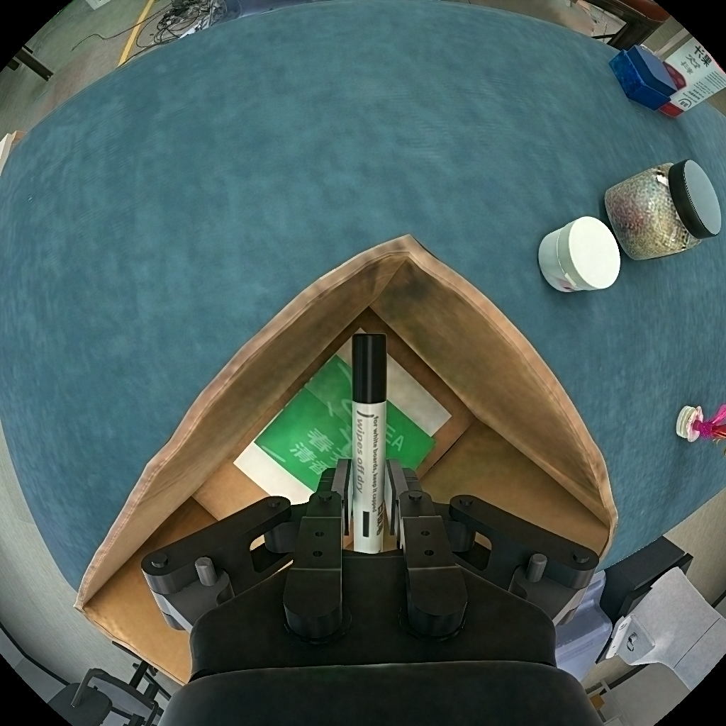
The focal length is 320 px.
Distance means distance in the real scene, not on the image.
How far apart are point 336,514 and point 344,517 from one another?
21 millimetres

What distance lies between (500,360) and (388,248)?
0.04 m

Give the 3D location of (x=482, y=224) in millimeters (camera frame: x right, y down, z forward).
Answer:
(92, -107, 220)

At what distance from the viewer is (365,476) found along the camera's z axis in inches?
5.64

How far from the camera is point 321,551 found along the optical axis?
7.2cm

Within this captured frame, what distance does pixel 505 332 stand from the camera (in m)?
0.07

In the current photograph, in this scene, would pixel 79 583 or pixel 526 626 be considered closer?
pixel 526 626

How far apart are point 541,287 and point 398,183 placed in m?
0.14

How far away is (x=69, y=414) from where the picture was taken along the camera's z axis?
0.23 meters

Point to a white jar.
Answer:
(546, 267)

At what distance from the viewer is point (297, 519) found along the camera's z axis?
4.06 inches

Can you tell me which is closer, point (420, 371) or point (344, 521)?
point (344, 521)

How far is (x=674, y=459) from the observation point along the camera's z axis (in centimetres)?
25.1

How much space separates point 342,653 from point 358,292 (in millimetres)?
98

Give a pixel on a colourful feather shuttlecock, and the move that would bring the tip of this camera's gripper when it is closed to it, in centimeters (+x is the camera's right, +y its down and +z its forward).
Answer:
(693,425), offset (38.1, 1.5, 7.5)

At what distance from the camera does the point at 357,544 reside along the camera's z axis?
150 mm

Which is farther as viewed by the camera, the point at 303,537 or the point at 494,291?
the point at 494,291

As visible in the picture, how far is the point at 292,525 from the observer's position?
0.10m

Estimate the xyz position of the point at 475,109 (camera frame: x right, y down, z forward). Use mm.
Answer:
(99, -223, 208)
